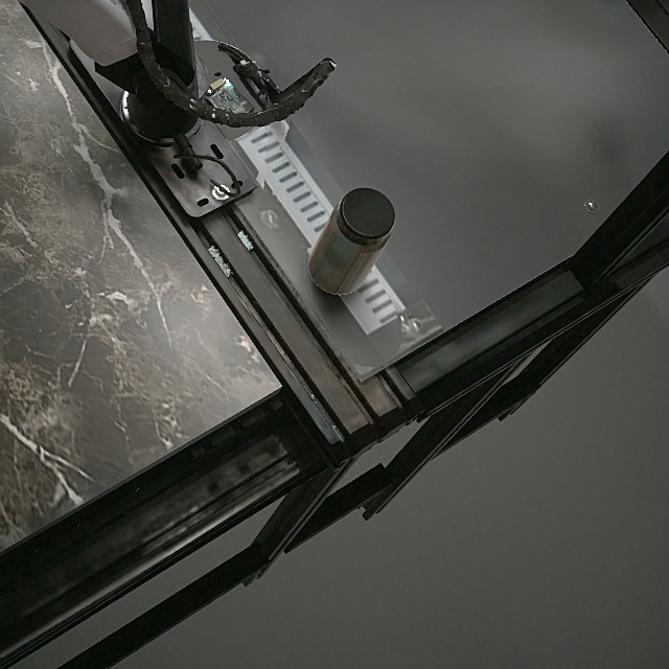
(1) what is distance of the jar located at <351, 253> to the camera
[A] 52 cm
[B] 114 cm
Solution: [B] 114 cm
(2) What is the distance between the camera and the surface at <402, 465>?
[A] 281 cm
[B] 441 cm
[C] 179 cm
[D] 114 cm
Solution: [C] 179 cm
(3) Estimate the camera's range to the surface at <393, 360>.
[A] 170 cm
[B] 120 cm
[C] 85 cm
[D] 240 cm
Solution: [B] 120 cm
(4) Let me know the depth of the surface at <142, 278>.
[A] 50 cm
[B] 118 cm
[C] 33 cm
[D] 77 cm
Solution: [B] 118 cm
(5) Please tell me the depth of the surface at <616, 248> as seen from the camera.
[A] 350 cm
[B] 206 cm
[C] 121 cm
Solution: [C] 121 cm
(6) Could you tell me how far apart the jar located at <351, 253> and the surface at <616, 248> really are?
[A] 45 cm
[B] 23 cm
[C] 12 cm
[D] 6 cm
Solution: [B] 23 cm
(7) 210 cm: is the surface at <337, 70> farther than that from the camera?
[A] No
[B] Yes
Solution: [A] No
(8) Tell me if the surface at <607, 104> is nearer to the camera than 240 cm.
[A] Yes
[B] No
Solution: [A] Yes
